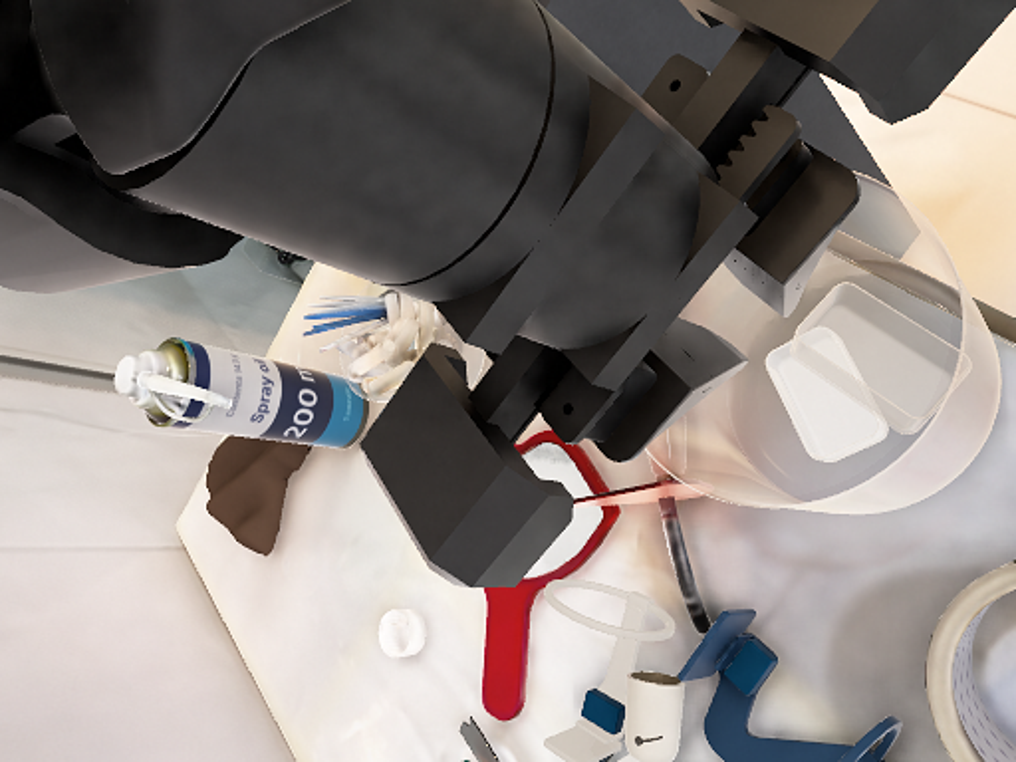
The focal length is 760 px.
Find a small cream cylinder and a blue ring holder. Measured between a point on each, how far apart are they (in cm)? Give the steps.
Small cream cylinder: at (649, 701), depth ≈ 34.8 cm
Blue ring holder: at (757, 661), depth ≈ 33.3 cm
Difference in the image plane ≈ 5.0 cm
Depth difference = 34.8 - 33.3 = 1.5 cm
Distance = √(difference in the image plane² + depth difference²) = √(5.0² + 1.5²) = 5.2 cm
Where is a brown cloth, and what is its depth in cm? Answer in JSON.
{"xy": [258, 489], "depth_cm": 57.9}
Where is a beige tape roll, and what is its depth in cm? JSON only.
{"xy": [969, 743], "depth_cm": 25.1}
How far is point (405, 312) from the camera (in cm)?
46.3
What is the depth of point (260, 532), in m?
0.572
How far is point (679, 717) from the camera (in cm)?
35.1
